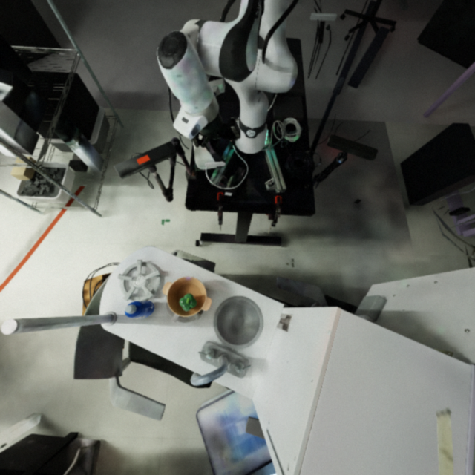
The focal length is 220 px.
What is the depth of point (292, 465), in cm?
33.5
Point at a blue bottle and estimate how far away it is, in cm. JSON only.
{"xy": [148, 311], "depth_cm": 68.5}
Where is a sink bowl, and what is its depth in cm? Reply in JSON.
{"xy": [233, 326], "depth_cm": 79.8}
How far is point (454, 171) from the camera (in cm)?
152.6
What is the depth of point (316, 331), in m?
0.45
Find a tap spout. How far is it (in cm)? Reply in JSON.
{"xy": [223, 368], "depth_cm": 57.2}
